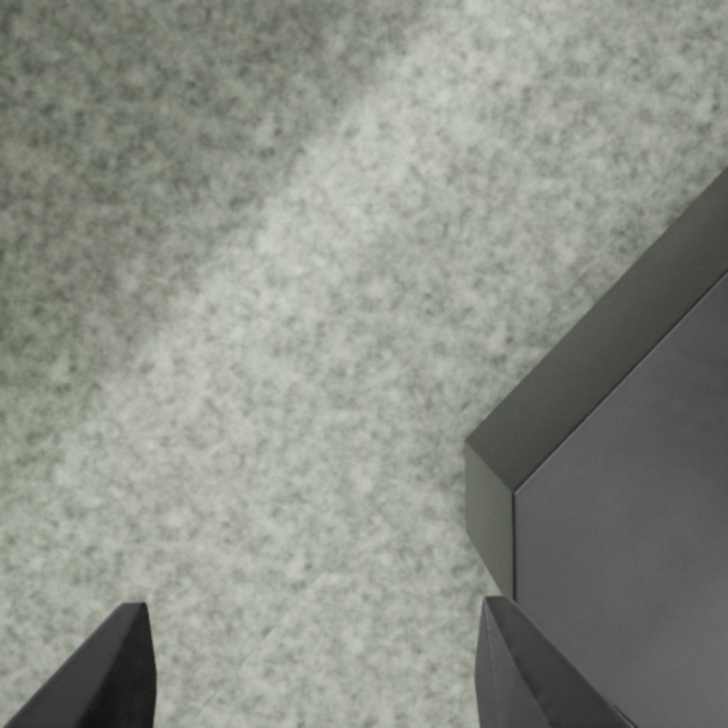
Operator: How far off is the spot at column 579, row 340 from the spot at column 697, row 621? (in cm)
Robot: 24.9 centimetres
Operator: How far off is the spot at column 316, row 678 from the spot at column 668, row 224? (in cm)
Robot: 55.3 centimetres
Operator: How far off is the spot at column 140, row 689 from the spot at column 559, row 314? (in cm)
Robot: 77.2 centimetres
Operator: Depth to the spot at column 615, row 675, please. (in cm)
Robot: 61.6 centimetres
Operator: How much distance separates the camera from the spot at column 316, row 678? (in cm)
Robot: 85.6 centimetres
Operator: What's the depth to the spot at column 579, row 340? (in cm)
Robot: 75.3 centimetres
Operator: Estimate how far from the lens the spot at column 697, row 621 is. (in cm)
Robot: 61.6 centimetres
